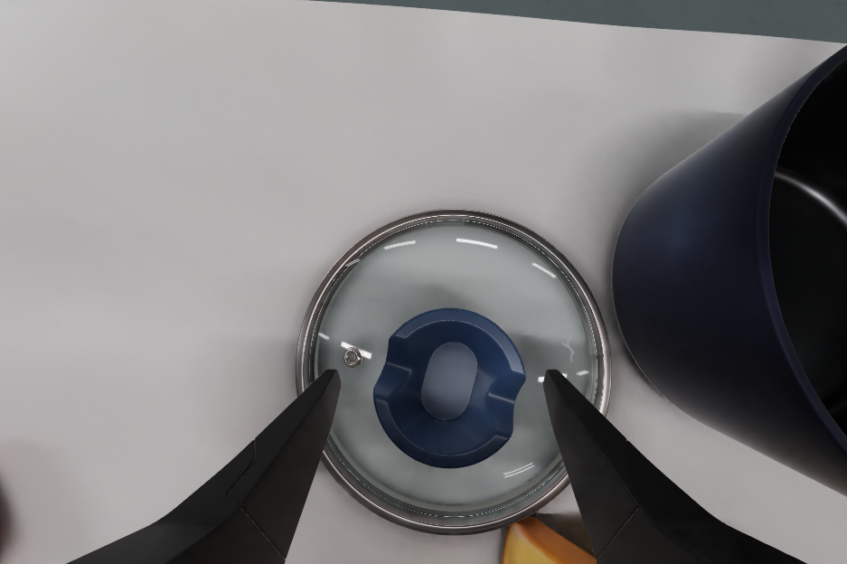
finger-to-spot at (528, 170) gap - 133 millimeters
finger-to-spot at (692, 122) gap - 221 millimeters
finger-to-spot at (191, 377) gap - 150 millimeters
